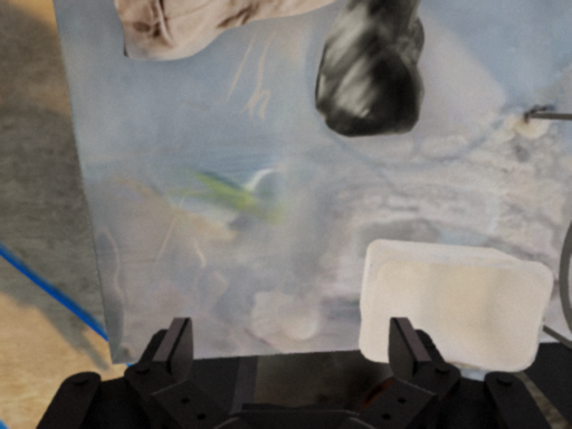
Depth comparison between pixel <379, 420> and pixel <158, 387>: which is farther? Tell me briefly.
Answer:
My answer is pixel <158, 387>.
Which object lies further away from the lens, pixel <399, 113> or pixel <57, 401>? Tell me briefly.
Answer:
Pixel <399, 113> is further away.
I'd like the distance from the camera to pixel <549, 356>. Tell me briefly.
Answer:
It's about 83.3 cm away.
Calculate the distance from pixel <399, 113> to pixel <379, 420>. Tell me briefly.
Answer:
Roughly 26.3 cm in a straight line.
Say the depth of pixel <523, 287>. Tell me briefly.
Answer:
Close to 35.3 cm.
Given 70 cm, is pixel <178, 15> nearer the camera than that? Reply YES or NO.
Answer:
YES
